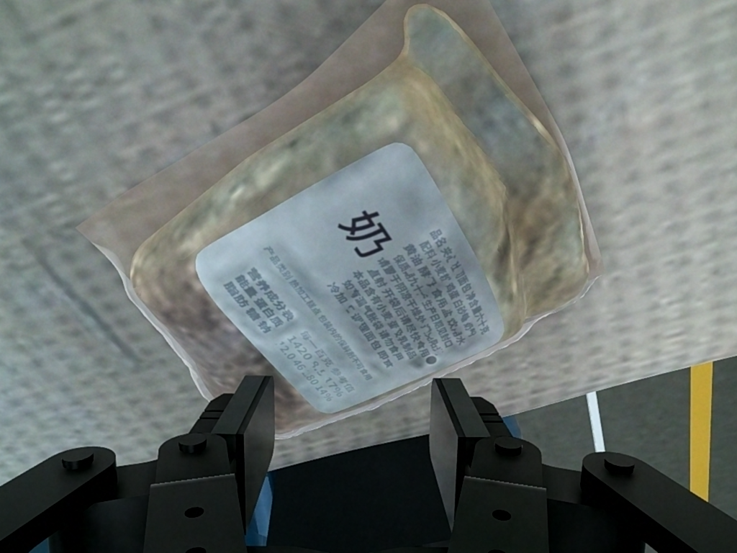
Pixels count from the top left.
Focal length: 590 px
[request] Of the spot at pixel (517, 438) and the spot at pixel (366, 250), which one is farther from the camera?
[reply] The spot at pixel (366, 250)
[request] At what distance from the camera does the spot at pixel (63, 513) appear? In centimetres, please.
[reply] 9.1 cm
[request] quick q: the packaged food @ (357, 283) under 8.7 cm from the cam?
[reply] No
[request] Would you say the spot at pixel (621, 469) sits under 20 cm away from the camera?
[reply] Yes
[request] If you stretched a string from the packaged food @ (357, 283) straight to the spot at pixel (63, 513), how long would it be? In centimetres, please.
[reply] 8.8 cm
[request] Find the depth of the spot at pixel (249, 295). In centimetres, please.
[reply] 16.0 cm
